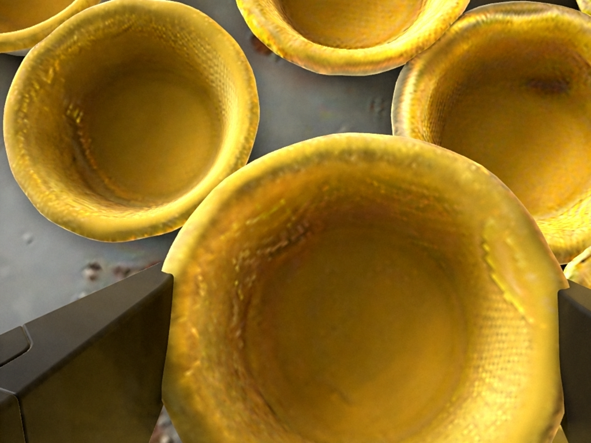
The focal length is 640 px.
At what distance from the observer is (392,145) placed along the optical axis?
10.6cm

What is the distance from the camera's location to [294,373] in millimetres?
114

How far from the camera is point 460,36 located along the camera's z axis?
0.158 meters

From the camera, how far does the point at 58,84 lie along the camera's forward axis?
0.548 ft

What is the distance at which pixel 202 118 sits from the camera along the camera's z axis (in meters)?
0.173

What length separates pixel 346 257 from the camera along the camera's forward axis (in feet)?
0.389

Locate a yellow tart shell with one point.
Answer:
(113, 89)

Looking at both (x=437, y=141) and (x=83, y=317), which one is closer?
(x=83, y=317)

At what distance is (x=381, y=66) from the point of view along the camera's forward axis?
0.157 metres

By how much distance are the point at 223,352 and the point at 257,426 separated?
0.043 ft

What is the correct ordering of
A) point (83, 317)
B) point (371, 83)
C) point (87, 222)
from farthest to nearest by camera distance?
1. point (371, 83)
2. point (87, 222)
3. point (83, 317)

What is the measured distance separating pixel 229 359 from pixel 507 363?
45 mm

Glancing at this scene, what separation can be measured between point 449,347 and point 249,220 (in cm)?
4.2

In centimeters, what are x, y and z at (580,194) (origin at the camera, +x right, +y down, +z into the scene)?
(7.1, -0.7, 16.1)

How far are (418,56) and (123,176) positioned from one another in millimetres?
81

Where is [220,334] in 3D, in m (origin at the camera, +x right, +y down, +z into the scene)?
(-0.013, 0.019, 0.108)

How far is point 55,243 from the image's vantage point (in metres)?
0.170

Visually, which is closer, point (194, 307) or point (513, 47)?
point (194, 307)
